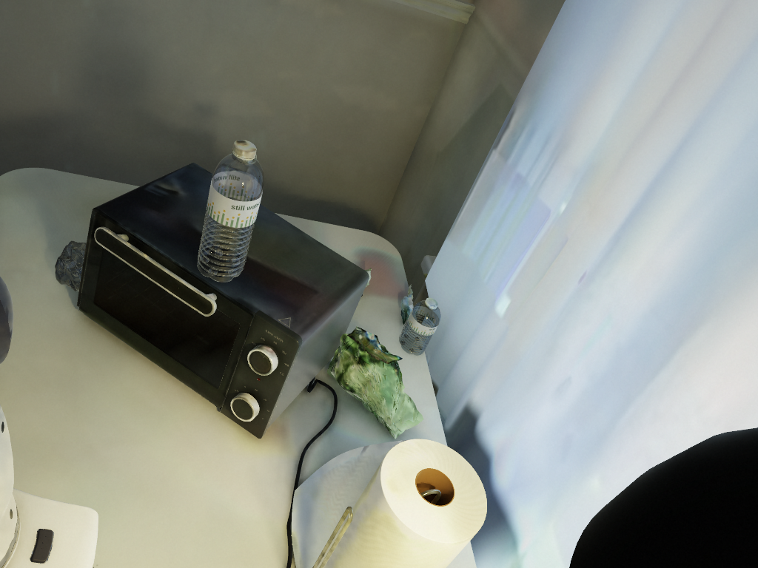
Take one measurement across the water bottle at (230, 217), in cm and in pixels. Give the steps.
Real size ≈ 6.2 cm
Endpoints: (205, 212), (255, 222)
Size in the image = sqrt((255 - 205)^2 + (222 - 212)^2) = 51 px
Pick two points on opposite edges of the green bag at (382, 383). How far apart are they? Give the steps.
Real size ≈ 18.3 cm
Endpoints: (339, 341), (421, 421)
Size in the image = sqrt((421 - 339)^2 + (421 - 341)^2) = 115 px
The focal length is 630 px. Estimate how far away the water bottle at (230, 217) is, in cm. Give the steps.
Distance = focal length * real size / size in the image = 630 * 6.2 / 51 = 76.6 cm
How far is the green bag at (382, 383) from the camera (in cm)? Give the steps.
Distance = focal length * real size / size in the image = 630 * 18.3 / 115 = 100.3 cm
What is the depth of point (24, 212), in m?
1.118
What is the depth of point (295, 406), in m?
1.000
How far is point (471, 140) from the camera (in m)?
1.465
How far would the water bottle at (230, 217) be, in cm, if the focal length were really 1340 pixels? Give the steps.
Distance = focal length * real size / size in the image = 1340 * 6.2 / 51 = 162.9 cm
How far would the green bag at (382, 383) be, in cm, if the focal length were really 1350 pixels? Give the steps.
Distance = focal length * real size / size in the image = 1350 * 18.3 / 115 = 214.8 cm
